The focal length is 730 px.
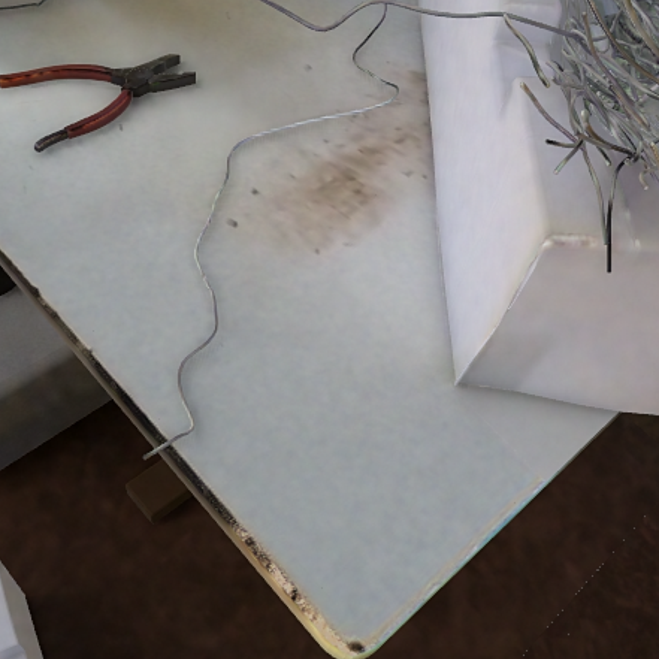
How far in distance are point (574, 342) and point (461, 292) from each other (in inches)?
4.44

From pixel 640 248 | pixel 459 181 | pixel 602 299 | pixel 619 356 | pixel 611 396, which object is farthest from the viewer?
pixel 459 181

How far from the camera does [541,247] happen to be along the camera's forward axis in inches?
17.57

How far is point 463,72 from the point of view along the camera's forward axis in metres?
0.68

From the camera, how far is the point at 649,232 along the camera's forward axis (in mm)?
452

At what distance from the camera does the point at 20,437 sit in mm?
1195

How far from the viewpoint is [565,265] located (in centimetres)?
45.7

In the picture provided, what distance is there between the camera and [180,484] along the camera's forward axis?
1276mm

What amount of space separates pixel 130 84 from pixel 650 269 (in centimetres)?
53.5

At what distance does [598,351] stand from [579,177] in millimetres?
137

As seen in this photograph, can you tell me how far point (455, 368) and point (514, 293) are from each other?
139 millimetres

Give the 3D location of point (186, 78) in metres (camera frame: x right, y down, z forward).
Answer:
(-0.148, -0.258, 0.770)

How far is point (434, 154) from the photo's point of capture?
0.76 metres

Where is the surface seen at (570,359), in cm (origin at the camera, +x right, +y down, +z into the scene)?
(18.2, 2.3, 55.3)

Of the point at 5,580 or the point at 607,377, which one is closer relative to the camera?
the point at 607,377

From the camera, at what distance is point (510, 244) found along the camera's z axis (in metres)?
0.50

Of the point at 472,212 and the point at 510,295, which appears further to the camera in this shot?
the point at 472,212
